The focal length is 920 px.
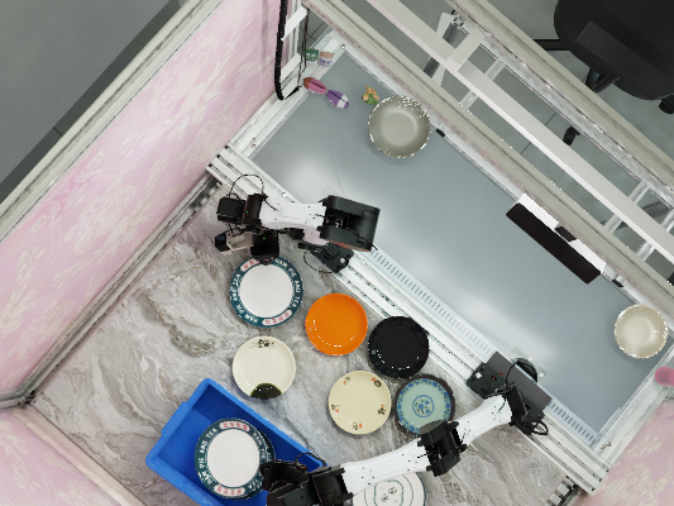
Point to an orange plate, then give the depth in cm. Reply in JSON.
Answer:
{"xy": [338, 315], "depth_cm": 224.8}

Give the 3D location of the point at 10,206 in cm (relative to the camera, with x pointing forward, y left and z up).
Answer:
(124.3, 44.1, 6.2)

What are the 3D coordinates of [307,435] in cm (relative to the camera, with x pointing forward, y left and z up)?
(222.1, 7.0, -44.1)

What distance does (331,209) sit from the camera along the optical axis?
6.086ft

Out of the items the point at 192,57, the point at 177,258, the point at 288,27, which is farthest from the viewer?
the point at 177,258

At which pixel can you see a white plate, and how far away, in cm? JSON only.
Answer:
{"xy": [251, 285], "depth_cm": 223.9}

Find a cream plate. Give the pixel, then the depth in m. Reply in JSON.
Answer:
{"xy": [257, 362], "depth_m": 2.223}

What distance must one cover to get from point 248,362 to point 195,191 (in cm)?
44.8

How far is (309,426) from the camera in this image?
2.223m

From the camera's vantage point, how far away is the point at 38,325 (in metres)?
1.969

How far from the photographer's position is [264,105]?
229.0 cm

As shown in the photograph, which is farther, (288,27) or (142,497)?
(142,497)

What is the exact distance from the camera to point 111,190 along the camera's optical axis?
5.603 feet

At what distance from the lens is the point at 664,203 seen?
7.612ft

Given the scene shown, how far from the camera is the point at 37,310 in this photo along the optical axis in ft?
6.124

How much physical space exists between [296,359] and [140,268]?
1.464 feet

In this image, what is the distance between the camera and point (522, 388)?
7.420 feet

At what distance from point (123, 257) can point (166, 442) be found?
450mm

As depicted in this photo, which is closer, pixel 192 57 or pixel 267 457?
pixel 192 57

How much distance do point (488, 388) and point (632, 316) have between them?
408 mm
